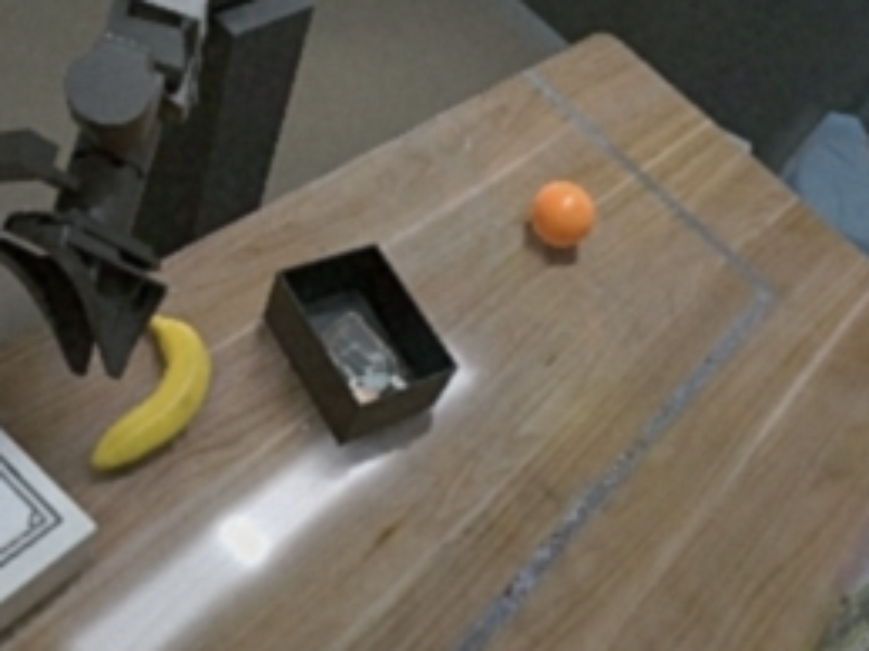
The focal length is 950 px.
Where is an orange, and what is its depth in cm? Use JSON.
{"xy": [561, 209], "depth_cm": 111.4}
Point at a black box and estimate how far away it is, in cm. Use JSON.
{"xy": [347, 280], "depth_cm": 99.1}
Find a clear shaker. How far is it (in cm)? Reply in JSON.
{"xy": [364, 347], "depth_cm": 92.6}
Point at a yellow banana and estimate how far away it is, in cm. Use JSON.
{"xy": [115, 447], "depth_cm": 79.7}
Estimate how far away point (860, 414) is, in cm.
120.3
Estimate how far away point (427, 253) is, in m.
1.09
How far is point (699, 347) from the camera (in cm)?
116.5
